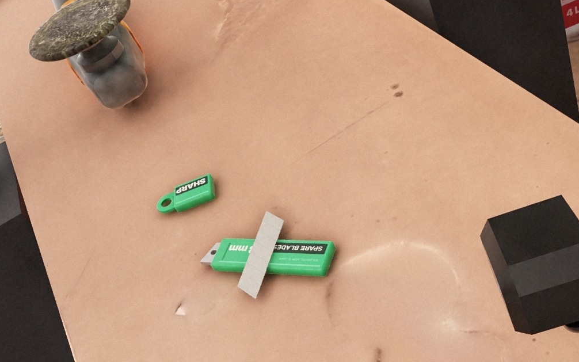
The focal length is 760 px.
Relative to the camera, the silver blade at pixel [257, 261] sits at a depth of 53.4 cm.
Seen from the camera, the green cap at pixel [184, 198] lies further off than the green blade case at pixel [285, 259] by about 8.9 cm.
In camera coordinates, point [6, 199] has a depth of 74.1 cm.
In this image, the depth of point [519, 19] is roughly 79.9 cm.
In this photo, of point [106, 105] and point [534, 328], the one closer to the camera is point [534, 328].
